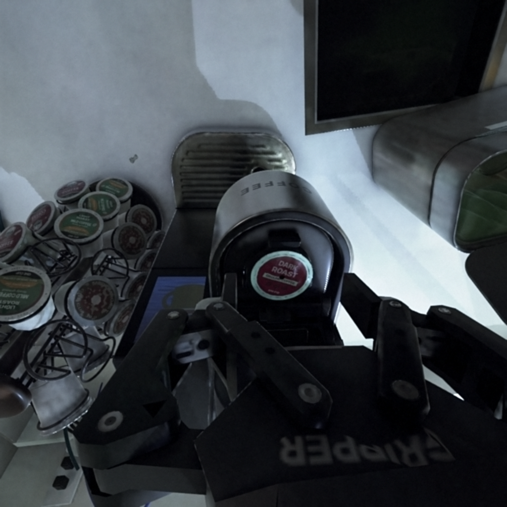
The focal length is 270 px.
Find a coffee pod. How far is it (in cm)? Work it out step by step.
Position in the image: (131, 247)
Edge pixels: (117, 228), (144, 252)
Apparent span = √((144 − 117)² + (252 − 228)²) = 36 px
True span ≈ 4.9 cm
Depth = focal length × true span / apparent span = 270 × 4.9 / 36 = 36.8 cm
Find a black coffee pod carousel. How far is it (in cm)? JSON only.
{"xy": [14, 391], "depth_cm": 21.9}
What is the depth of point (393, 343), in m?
0.089
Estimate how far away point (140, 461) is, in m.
0.065
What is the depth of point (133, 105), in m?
0.404
